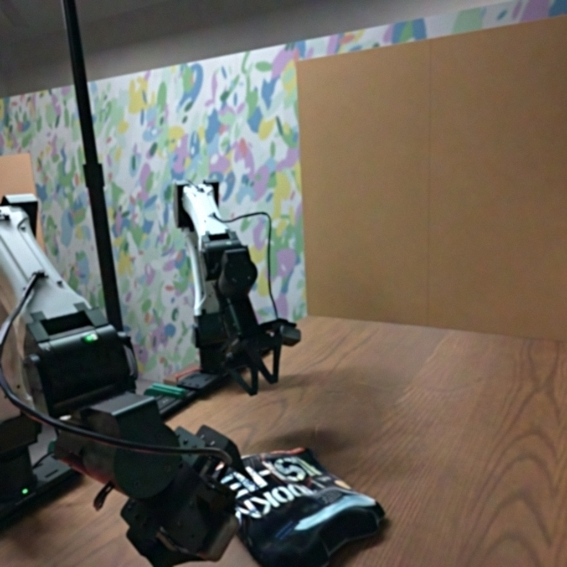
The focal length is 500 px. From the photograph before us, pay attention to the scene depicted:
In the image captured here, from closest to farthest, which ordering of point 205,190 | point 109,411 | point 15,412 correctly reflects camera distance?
point 109,411
point 15,412
point 205,190

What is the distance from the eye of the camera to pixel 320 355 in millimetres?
1296

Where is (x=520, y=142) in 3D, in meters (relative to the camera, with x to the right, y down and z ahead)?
(0.588, -0.350, 1.251)

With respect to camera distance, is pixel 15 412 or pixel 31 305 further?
pixel 15 412

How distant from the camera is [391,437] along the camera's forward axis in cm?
88.7

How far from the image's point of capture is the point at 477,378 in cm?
110.9

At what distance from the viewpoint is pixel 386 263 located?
1.490 m

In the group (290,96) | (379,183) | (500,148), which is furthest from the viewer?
(290,96)

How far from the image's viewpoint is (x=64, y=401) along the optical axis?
451mm

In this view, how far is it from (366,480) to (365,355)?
527 millimetres

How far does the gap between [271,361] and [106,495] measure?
0.901 metres

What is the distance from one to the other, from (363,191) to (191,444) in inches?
43.71

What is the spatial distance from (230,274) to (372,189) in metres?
0.779

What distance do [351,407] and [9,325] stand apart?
0.746 meters

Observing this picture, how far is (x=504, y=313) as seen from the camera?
1357 millimetres

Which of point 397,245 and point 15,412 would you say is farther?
point 397,245

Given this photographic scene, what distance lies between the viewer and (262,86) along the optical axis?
228.0 centimetres

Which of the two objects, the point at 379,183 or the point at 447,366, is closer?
the point at 447,366

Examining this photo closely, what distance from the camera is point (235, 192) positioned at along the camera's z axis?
97.50 inches

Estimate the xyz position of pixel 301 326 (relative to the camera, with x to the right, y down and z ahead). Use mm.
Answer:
(55, 133, 1537)

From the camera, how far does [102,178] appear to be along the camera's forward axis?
0.872 meters

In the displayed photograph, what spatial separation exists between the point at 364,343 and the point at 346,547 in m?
0.765

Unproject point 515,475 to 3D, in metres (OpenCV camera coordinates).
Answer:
(0.352, 0.291, 0.764)
